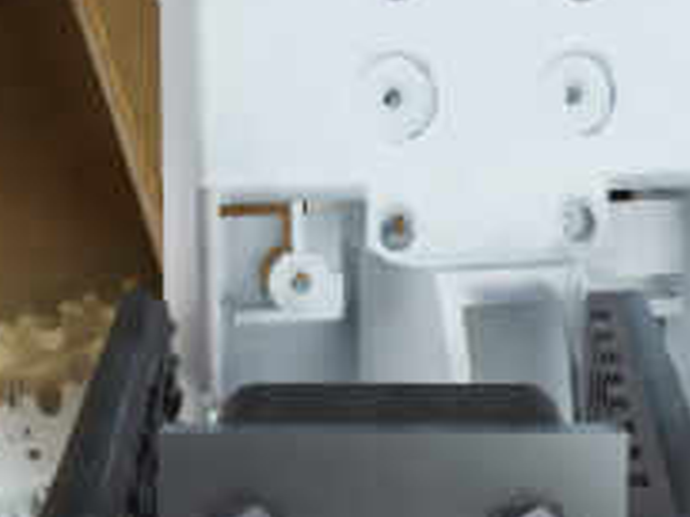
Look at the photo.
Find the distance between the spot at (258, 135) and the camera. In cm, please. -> 17.0
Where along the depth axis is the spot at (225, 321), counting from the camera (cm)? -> 20.0
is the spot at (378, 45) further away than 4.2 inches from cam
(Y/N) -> Y.
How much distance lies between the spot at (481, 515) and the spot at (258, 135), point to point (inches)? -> 3.7
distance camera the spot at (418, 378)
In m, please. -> 0.181
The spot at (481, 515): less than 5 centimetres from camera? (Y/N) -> N.
